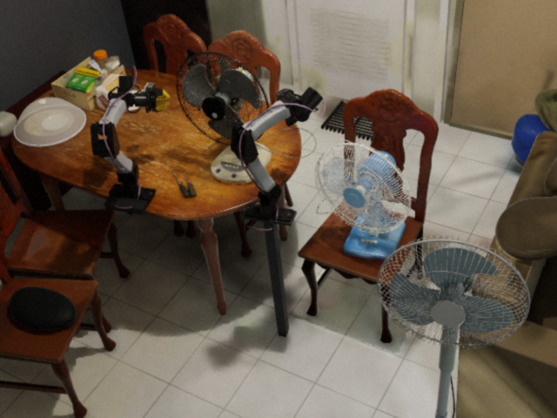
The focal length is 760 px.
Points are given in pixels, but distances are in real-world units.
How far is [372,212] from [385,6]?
181.3 cm

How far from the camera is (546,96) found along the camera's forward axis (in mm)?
4084

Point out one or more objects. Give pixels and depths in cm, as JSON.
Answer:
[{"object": "white dome cover", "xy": [44, 121], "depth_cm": 361.0}, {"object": "black oval cushion", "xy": [23, 304], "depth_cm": 318.1}, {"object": "wooden chair", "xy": [50, 233], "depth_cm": 361.1}]

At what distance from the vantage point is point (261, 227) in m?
4.165

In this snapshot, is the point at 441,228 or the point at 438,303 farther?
the point at 441,228

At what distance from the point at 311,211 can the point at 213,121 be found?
1.268 m

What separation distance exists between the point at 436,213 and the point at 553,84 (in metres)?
0.975

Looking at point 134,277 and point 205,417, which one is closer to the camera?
point 205,417

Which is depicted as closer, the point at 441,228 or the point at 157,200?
the point at 157,200

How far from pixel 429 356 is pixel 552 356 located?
2.644ft

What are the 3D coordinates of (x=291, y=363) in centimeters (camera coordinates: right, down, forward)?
(5.7, 70.2, 346.8)

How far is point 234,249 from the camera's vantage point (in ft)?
13.303

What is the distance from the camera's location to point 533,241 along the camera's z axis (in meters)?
2.882

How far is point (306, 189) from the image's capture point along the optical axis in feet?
14.355

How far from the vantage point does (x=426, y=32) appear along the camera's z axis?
4.437 meters

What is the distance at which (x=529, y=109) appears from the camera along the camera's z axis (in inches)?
173.20

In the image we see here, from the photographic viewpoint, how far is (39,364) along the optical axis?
358.1 cm

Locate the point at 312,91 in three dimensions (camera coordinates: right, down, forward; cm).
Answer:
(12.6, -44.4, 287.4)
